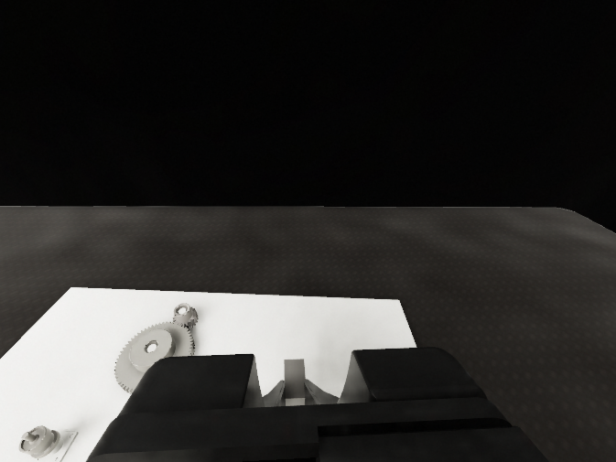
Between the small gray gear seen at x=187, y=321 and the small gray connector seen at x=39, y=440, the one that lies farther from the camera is the small gray gear.
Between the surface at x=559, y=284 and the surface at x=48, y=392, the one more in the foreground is the surface at x=48, y=392.
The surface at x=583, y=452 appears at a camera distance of 7.2 in.
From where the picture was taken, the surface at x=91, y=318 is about 9.2 in away.
